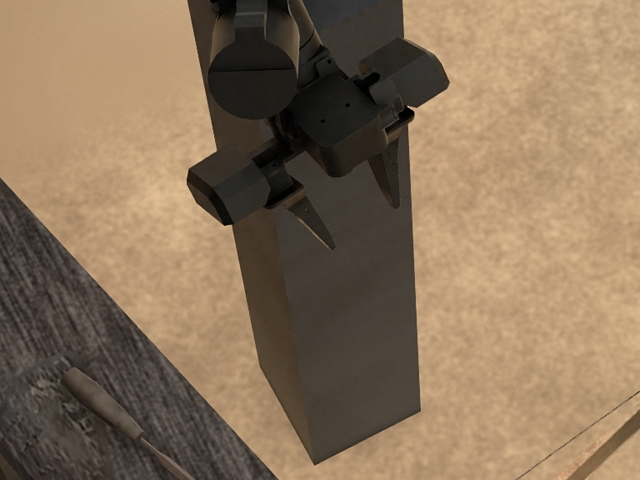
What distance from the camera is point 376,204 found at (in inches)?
97.90

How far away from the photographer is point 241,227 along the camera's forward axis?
265.2 cm

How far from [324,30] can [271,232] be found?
368 mm

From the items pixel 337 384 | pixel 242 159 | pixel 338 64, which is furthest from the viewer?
pixel 337 384

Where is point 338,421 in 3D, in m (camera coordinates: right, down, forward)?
(0.021, 0.204, 2.947)

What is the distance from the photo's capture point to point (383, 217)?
8.275 ft

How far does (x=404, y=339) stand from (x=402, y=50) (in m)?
1.050

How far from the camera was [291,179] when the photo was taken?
1.779 meters

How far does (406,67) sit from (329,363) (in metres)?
1.027

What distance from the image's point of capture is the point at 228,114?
236.8 centimetres

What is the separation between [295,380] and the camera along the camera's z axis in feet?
9.267

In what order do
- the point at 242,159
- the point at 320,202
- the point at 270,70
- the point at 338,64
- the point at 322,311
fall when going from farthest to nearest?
the point at 322,311, the point at 320,202, the point at 338,64, the point at 242,159, the point at 270,70

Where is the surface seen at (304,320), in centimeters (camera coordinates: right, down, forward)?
(-1.6, 8.1, 264.5)

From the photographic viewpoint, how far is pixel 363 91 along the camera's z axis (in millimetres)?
1750

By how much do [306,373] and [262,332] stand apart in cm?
14.0

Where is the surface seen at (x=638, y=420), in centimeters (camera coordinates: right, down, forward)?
(24.3, 13.8, 199.6)

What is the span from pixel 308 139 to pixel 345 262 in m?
0.848

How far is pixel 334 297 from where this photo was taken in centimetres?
263.1

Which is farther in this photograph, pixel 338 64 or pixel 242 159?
pixel 338 64

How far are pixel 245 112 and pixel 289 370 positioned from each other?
1177 mm

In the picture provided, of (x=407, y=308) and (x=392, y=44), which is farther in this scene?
(x=407, y=308)

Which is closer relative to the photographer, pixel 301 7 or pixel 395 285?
pixel 301 7

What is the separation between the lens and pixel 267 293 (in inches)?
106.57
